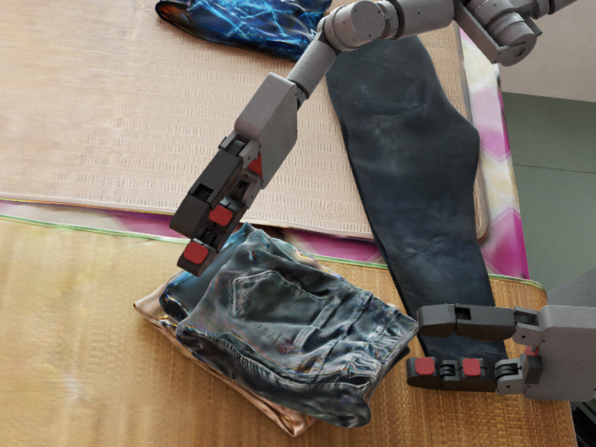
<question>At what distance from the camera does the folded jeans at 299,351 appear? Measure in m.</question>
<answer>2.08 m</answer>
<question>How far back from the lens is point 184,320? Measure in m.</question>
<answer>2.07 m</answer>
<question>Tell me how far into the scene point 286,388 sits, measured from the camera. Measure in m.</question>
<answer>2.04 m</answer>
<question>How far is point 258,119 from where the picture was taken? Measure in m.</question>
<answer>2.11 m</answer>
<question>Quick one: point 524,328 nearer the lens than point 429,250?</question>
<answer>yep</answer>
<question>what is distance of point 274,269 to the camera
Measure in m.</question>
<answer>2.20 m</answer>
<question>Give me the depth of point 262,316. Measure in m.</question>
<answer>2.13 m</answer>
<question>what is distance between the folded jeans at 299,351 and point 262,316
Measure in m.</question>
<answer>0.09 m</answer>
